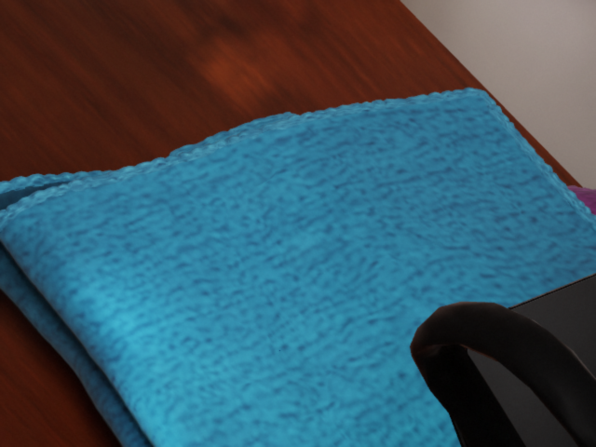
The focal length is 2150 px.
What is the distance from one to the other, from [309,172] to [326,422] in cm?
7.1

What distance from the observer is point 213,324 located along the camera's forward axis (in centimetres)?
51.2

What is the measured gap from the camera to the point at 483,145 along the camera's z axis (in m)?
0.568

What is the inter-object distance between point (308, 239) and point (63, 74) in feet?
0.410

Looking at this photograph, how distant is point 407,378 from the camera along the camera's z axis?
514mm

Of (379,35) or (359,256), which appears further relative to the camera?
(379,35)

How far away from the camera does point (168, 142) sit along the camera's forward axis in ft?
2.066

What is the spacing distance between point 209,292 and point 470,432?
22.5 centimetres

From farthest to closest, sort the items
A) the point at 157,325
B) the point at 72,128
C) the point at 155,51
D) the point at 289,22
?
1. the point at 289,22
2. the point at 155,51
3. the point at 72,128
4. the point at 157,325

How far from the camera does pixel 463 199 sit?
0.551m

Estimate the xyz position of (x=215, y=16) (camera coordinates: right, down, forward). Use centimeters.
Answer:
(-2.6, -6.5, 67.9)

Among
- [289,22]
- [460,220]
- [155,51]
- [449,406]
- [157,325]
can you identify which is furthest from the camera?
[289,22]

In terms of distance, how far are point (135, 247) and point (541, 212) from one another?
109mm

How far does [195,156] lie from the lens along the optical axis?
1.779 ft

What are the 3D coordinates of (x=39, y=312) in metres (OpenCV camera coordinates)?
(-0.064, 0.022, 0.529)

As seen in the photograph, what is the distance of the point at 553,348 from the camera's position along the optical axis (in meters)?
0.259

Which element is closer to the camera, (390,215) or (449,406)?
(449,406)

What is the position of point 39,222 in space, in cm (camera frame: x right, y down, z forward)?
(-6.3, 0.0, 52.1)

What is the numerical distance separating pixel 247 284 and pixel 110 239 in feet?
0.114

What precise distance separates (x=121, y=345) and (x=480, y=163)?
0.377 ft

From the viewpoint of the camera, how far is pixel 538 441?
35.0 centimetres

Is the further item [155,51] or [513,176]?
[155,51]

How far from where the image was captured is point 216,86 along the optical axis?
2.158 ft
